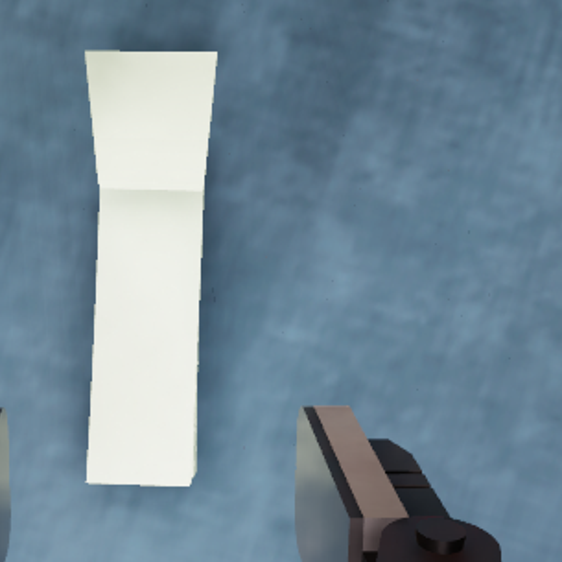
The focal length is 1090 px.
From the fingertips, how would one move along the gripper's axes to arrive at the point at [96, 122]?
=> left: 9 millimeters; up: 47 millimeters; forward: 30 millimeters
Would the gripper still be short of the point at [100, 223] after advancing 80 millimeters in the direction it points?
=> no
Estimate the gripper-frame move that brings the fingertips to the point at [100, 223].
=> left: 10 millimeters; up: 25 millimeters; forward: 58 millimeters
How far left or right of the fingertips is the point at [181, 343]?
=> right: 6 millimeters
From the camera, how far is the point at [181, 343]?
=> 205 millimeters
